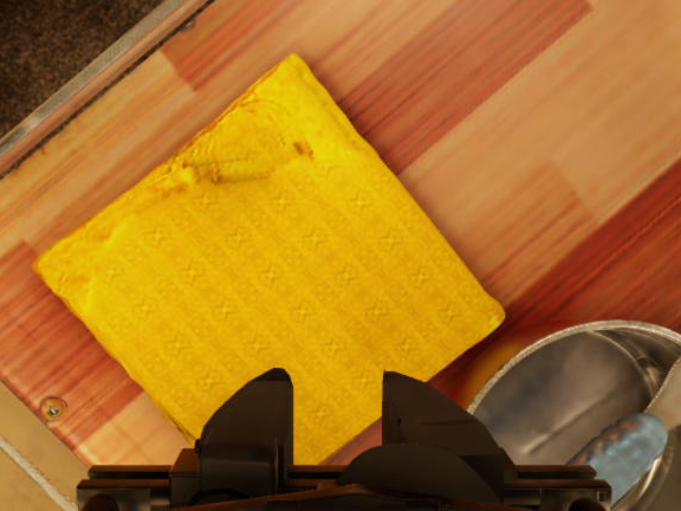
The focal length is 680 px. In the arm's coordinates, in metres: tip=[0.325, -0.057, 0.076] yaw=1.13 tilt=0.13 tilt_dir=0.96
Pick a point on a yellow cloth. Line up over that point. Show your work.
Yellow cloth: at (283, 186)
Spot straight below the gripper: (313, 368)
Error right in the picture ~ -0.009 m
Error up in the picture ~ 0.057 m
Picture right, in the arm's axes = (cos(yaw), sin(yaw)) = (cos(1.13), sin(1.13)) = (0.427, 0.904)
Picture up, in the arm's axes = (-sin(yaw), cos(yaw)) = (-0.904, 0.427)
Move = error right * picture right + error up * picture up = -0.009 * (0.427, 0.904) + 0.057 * (-0.904, 0.427) = (-0.055, 0.016) m
Goal = tip + move = (0.325, -0.057) + (-0.055, 0.016) = (0.270, -0.041) m
Distance to move = sqrt((-0.055)**2 + 0.016**2) = 0.057 m
Lined up before moving (within 0.02 m)? 0.057 >= 0.02, so no
